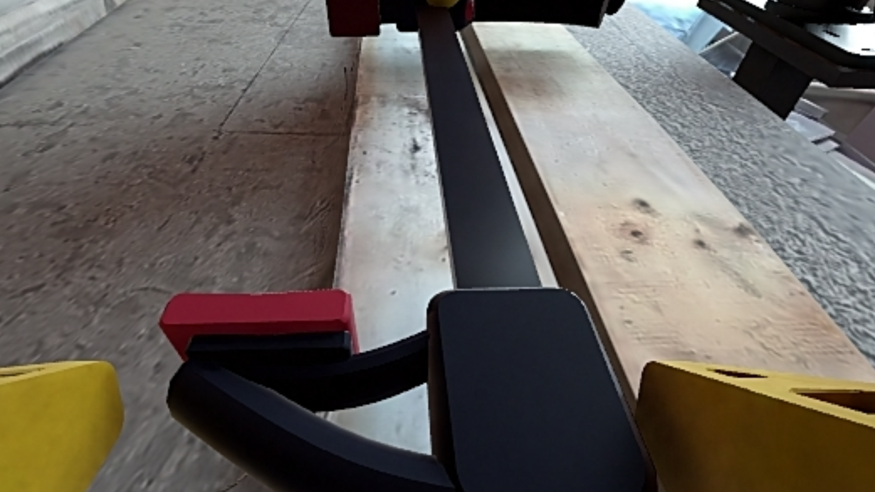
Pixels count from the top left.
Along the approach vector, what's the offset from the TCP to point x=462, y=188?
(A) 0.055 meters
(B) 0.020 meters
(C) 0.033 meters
A
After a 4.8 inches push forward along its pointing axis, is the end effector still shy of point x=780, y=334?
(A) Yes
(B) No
B
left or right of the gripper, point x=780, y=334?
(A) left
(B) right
B
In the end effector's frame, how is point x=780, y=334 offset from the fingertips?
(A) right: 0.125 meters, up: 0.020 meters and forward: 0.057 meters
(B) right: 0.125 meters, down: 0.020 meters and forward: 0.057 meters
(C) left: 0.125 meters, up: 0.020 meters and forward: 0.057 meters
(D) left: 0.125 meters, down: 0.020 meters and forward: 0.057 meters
B
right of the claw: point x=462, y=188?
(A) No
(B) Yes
B
